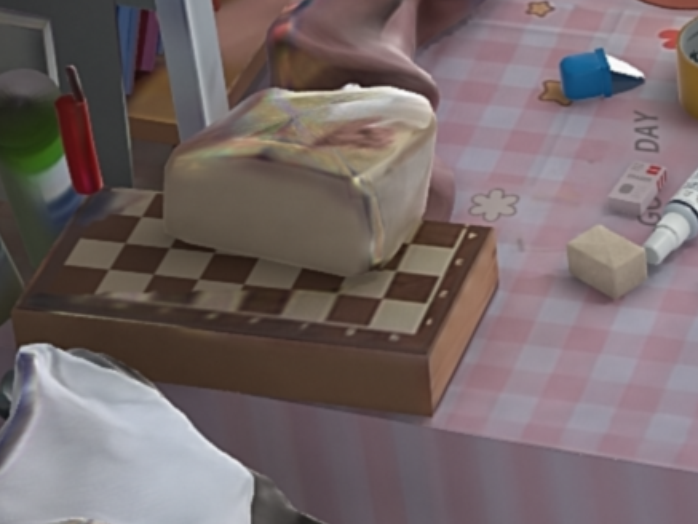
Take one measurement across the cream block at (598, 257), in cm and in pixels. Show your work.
Real size ≈ 5.6 cm
Opposite edges: (569, 241), (642, 281)
Size in pixels = √((642 - 569)² + (281 - 241)²) = 83 px
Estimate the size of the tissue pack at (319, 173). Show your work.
Real size ≈ 17.0 cm
Opposite edges: (174, 149), (427, 191)
Size in pixels = √((427 - 174)² + (191 - 149)²) = 256 px
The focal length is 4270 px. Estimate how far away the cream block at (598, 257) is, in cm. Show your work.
Distance from the camera = focal length × real size / size in pixels = 4270 × 5.6 / 83 = 288.1 cm
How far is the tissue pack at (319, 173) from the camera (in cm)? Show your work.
Distance from the camera = focal length × real size / size in pixels = 4270 × 17.0 / 256 = 283.6 cm
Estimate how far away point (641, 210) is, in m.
2.96
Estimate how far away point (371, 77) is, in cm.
298.8
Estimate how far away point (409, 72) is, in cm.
299.7
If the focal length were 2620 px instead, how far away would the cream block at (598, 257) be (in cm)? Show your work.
Distance from the camera = focal length × real size / size in pixels = 2620 × 5.6 / 83 = 176.8 cm
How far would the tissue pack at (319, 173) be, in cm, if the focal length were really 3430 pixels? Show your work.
Distance from the camera = focal length × real size / size in pixels = 3430 × 17.0 / 256 = 227.8 cm
